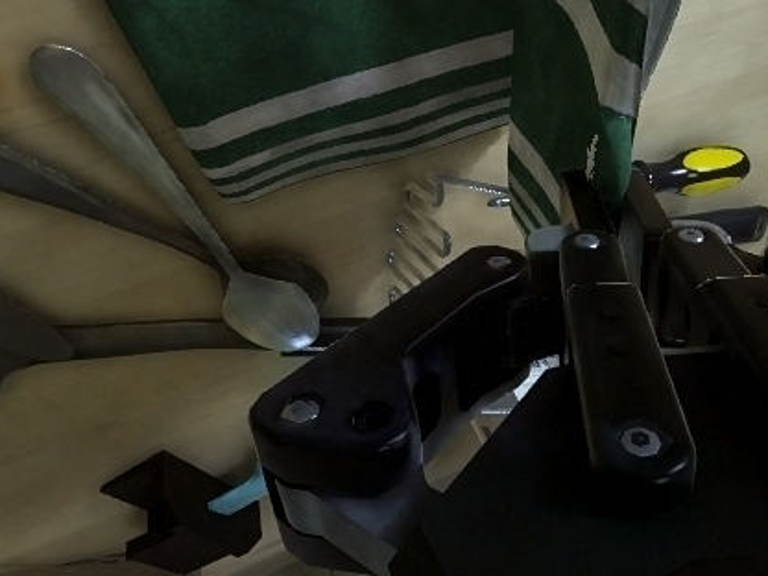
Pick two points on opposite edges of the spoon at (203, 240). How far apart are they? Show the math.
True size ≈ 18.4 cm
Opposite edges: (31, 53), (303, 348)
Size in pixels = sqrt((303 - 31)^2 + (348 - 53)^2) = 401 px
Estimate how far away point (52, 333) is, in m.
0.311
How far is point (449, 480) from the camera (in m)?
0.615
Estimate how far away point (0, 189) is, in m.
0.257
